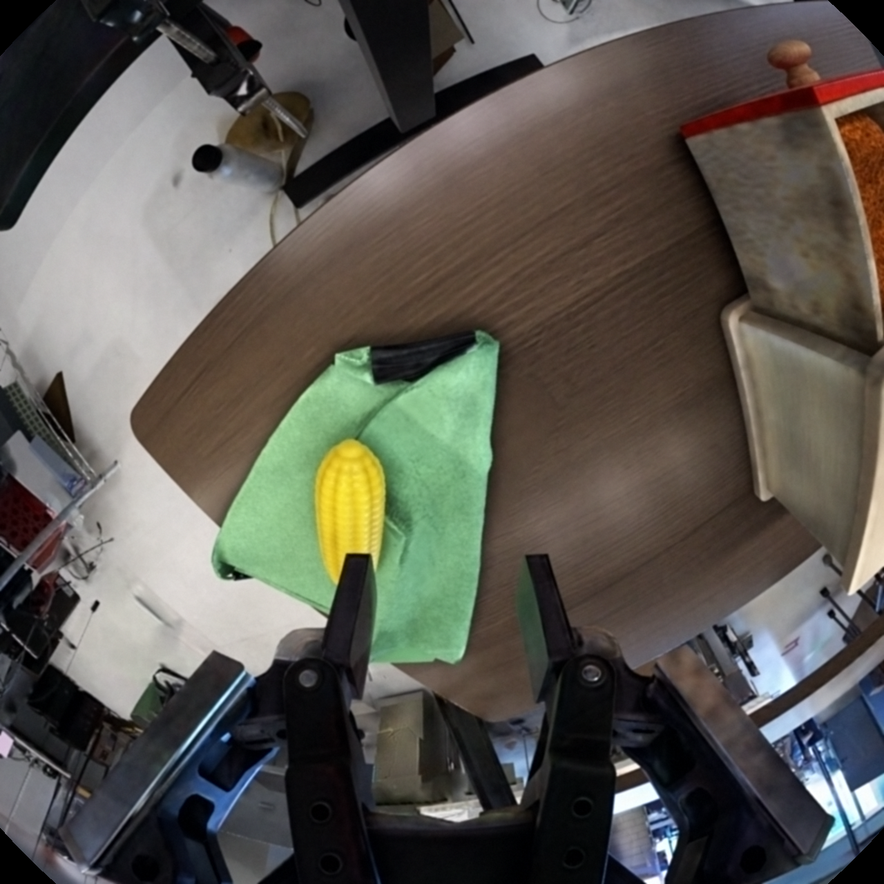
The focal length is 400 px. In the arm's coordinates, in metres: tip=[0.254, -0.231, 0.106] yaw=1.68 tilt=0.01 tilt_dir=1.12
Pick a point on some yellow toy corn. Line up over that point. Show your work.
Yellow toy corn: at (359, 487)
Going straight down, the gripper lands at: (443, 435)
Gap right in the image ≈ -0.037 m
Gap up in the image ≈ -0.010 m
Image right, in the arm's axes = (cos(yaw), sin(yaw)) = (cos(1.68), sin(1.68)) = (-0.109, 0.994)
Image up, in the arm's axes = (-sin(yaw), cos(yaw)) = (-0.994, -0.109)
Move = gap right * image right + gap up * image up = -0.037 * (-0.109, 0.994) + (-0.010) * (-0.994, -0.109) = (0.014, -0.036) m
New position = tip + move = (0.254, -0.231) + (0.014, -0.036) = (0.268, -0.267) m
Distance to move = sqrt(0.014^2 + (-0.036)^2) = 0.039 m
Lined up before moving (within 0.02 m)? 0.039 >= 0.02, so no
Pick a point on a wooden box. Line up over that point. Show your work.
Wooden box: at (818, 288)
Going straight down, the gripper lands at: (443, 435)
Gap right in the image ≈ 0.156 m
Gap up in the image ≈ 0.096 m
Image right, in the arm's axes = (cos(yaw), sin(yaw)) = (cos(1.68), sin(1.68)) = (-0.109, 0.994)
Image up, in the arm's axes = (-sin(yaw), cos(yaw)) = (-0.994, -0.109)
Move = gap right * image right + gap up * image up = 0.156 * (-0.109, 0.994) + 0.096 * (-0.994, -0.109) = (-0.112, 0.145) m
New position = tip + move = (0.254, -0.231) + (-0.112, 0.145) = (0.142, -0.086) m
Distance to move = sqrt((-0.112)^2 + 0.145^2) = 0.183 m
Lined up before moving (within 0.02 m)? 0.183 >= 0.02, so no
